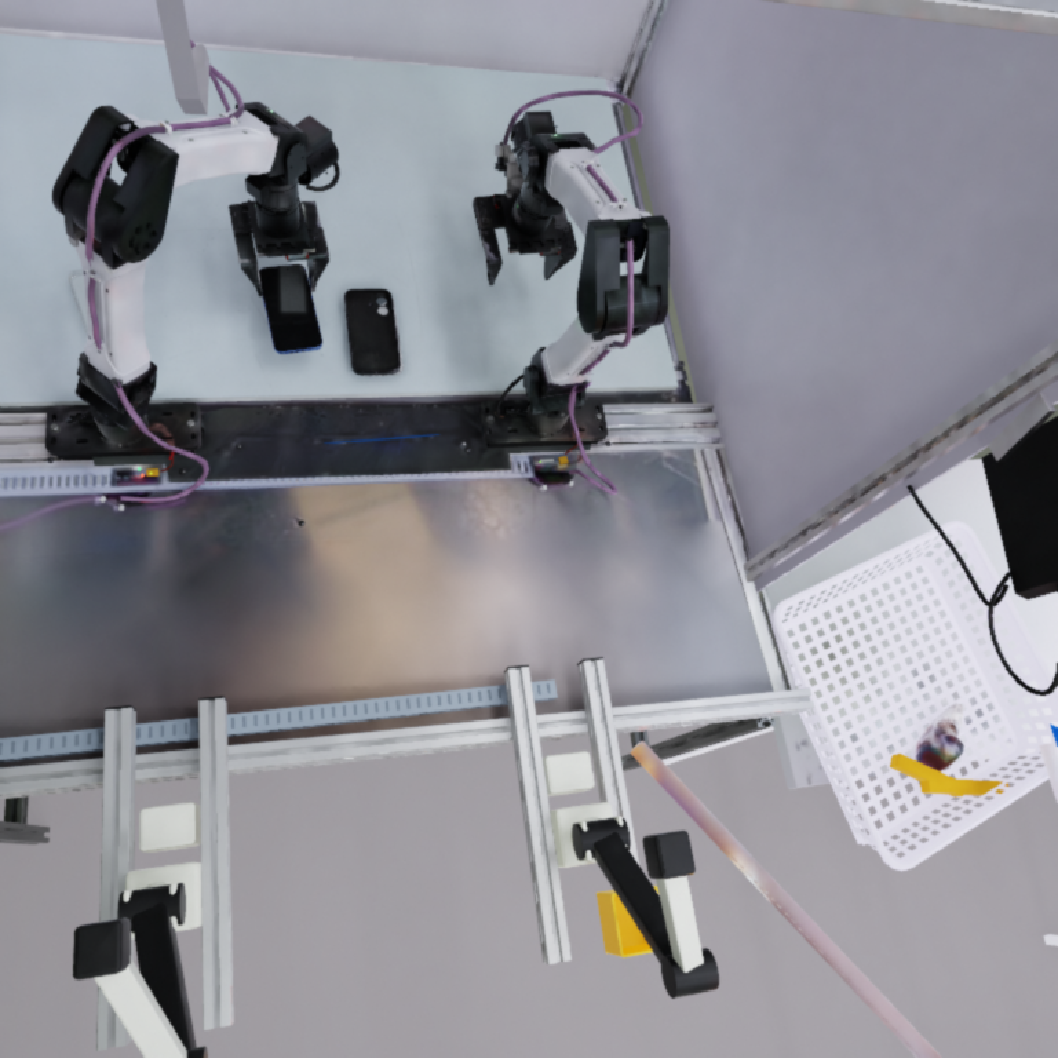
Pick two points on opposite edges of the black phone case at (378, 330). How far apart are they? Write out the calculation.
True span ≈ 7.6 cm
Edge pixels: (348, 334), (396, 329)
Span in pixels = √((396 − 348)² + (334 − 329)²) = 48 px
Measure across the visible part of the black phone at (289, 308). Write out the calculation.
True span ≈ 7.2 cm
Edge pixels: (266, 314), (313, 303)
Span in pixels = √((313 − 266)² + (314 − 303)²) = 48 px
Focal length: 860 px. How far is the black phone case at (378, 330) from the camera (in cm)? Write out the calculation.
Distance = focal length × true span / span in pixels = 860 × 7.6 / 48 = 136.2 cm
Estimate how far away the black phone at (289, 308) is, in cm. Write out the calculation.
Distance = focal length × true span / span in pixels = 860 × 7.2 / 48 = 129.0 cm
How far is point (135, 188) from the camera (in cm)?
87.1
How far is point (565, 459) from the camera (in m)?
1.363
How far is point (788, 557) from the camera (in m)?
1.252
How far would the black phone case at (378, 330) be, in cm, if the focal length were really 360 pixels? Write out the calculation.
Distance = focal length × true span / span in pixels = 360 × 7.6 / 48 = 57.0 cm
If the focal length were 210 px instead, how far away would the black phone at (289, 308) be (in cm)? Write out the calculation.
Distance = focal length × true span / span in pixels = 210 × 7.2 / 48 = 31.5 cm
